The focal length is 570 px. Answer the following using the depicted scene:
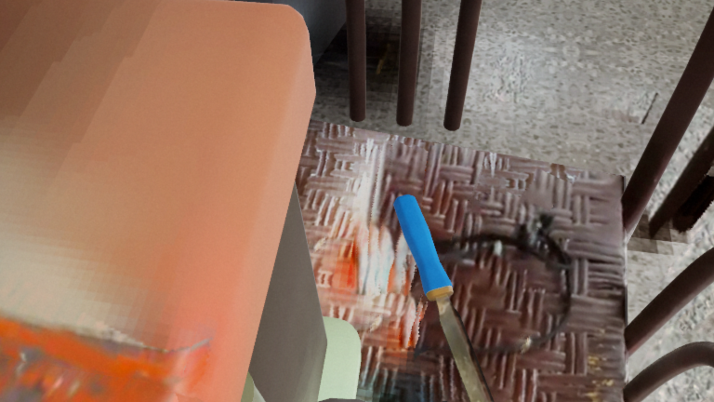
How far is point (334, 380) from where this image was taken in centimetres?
40.7

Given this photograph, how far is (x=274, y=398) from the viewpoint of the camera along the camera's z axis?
249 millimetres

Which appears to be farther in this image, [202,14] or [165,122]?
[202,14]

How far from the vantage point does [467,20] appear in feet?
1.605

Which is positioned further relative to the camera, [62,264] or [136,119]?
[136,119]

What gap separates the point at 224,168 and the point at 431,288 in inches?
13.54

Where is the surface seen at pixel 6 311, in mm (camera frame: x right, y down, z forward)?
(-81, 25, 129)

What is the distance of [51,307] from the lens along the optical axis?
129 mm

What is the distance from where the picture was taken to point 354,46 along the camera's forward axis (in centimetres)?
52.8

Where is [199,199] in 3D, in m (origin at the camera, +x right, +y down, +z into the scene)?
(-0.040, 0.000, 0.144)

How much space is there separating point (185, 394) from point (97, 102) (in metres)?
0.088

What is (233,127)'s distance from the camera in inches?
6.16

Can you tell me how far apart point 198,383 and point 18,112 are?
0.318 ft

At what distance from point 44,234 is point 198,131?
1.83 inches

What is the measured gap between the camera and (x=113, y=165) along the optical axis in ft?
0.491

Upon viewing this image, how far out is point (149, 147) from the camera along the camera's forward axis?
152 millimetres

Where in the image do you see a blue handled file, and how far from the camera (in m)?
[438,279], 0.474 m

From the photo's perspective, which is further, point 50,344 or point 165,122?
point 165,122
